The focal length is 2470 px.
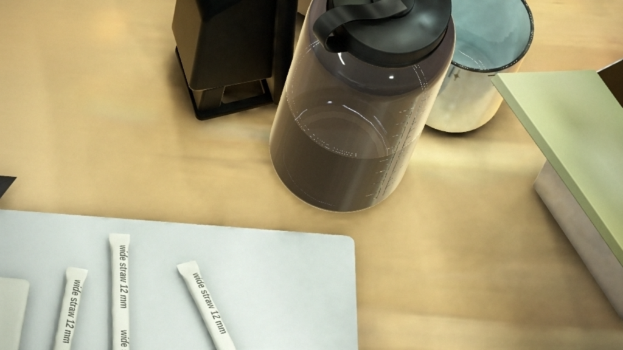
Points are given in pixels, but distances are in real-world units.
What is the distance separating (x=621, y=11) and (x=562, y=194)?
17.2cm

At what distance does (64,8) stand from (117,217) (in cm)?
15.6

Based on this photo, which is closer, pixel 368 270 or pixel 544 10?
pixel 368 270

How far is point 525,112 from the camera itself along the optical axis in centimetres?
139.4

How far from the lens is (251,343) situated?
151.2cm

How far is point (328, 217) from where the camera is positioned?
1.60 metres

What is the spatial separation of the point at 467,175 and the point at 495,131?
4.0 centimetres

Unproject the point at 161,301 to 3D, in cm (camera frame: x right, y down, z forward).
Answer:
(-9.2, 7.8, 152.1)

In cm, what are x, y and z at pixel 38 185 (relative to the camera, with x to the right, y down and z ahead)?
(-17.5, 0.7, 158.0)

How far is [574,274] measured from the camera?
161.1 cm

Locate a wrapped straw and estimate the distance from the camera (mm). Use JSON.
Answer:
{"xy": [195, 276], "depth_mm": 1528}

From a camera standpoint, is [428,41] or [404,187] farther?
[404,187]

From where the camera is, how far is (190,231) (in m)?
1.56

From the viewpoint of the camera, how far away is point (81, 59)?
5.332 ft

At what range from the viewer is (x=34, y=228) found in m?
1.54

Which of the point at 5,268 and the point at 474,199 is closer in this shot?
the point at 5,268

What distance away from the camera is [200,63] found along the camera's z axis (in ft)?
5.09

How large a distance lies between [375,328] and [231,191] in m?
0.13
